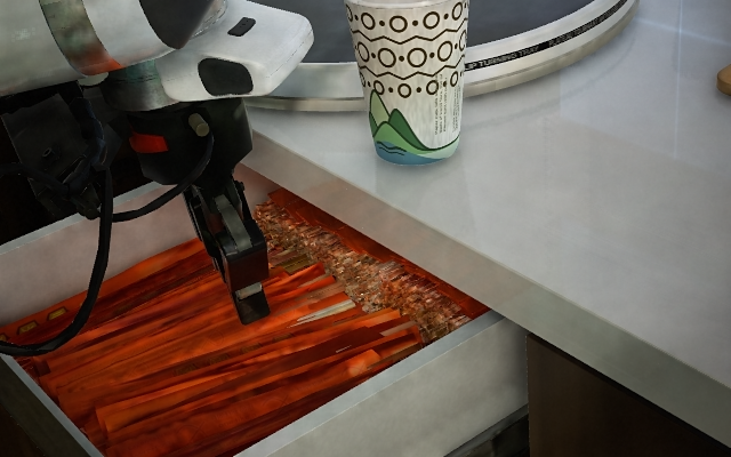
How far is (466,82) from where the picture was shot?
0.89m

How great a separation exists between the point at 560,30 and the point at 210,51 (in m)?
0.35

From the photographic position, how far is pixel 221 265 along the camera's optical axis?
0.76m

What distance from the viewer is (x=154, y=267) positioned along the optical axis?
0.98 meters

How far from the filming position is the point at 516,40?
89.1 centimetres

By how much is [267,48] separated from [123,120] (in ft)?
0.32

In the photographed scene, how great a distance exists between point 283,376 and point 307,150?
0.16m

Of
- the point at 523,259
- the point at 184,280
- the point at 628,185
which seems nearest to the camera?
the point at 523,259

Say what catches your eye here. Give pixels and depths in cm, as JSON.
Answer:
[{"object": "patterned paper cup", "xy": [428, 105], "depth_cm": 78.0}, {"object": "long orange packet", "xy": [133, 347], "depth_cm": 86.8}, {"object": "red-orange packet", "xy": [282, 397], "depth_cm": 81.1}]

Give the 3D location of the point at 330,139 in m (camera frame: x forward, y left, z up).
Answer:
(0.856, 0.025, 0.064)

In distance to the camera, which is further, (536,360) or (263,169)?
(263,169)

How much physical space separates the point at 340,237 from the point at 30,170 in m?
0.37

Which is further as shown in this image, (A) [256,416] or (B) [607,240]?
(A) [256,416]

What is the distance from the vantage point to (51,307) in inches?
36.62

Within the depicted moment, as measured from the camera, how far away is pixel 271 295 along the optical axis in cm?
91.1

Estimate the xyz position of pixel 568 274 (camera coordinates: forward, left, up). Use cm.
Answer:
(67.6, -11.6, -2.7)

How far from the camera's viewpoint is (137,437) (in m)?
0.78

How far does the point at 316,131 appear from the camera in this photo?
2.853 ft
